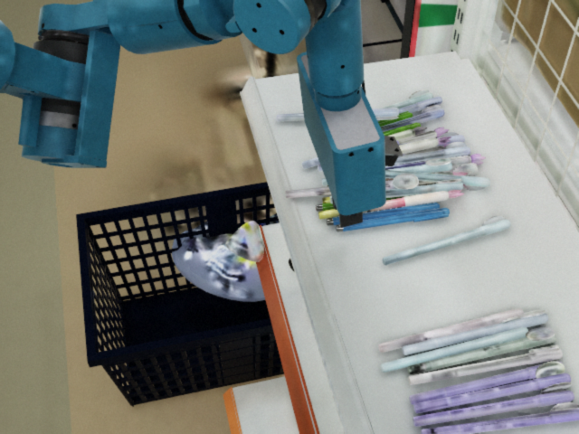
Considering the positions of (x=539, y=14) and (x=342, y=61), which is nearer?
(x=342, y=61)

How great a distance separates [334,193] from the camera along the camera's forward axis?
0.739m

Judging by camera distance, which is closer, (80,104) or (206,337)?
(80,104)

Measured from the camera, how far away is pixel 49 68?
2.401 feet

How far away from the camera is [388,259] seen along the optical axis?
0.843m

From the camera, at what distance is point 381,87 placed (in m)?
1.043

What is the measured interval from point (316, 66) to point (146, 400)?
3.895ft

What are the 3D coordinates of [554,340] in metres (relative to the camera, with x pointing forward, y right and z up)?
(0.777, 0.255, -0.119)

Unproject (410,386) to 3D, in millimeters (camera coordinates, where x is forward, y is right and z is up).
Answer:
(753, 113, -159)

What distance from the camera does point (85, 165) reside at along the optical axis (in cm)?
75.5

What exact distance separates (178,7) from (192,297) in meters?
1.294

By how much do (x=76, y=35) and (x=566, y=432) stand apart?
58.4cm

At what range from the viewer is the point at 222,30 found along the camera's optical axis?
0.648 m

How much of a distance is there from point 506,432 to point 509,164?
348mm

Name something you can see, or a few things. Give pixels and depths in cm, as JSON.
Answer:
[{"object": "light blue pen", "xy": [541, 318], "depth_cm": 79.0}, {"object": "purple pen", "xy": [557, 414], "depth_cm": 72.1}, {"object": "pale grey pen", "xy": [534, 356], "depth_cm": 76.1}, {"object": "black basket", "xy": [188, 344], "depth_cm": 149.8}, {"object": "bright blue pen", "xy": [410, 218], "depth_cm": 88.2}]

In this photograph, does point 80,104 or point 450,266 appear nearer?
point 80,104

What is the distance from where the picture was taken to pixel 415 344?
30.46 inches

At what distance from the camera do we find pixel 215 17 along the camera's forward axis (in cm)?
64.2
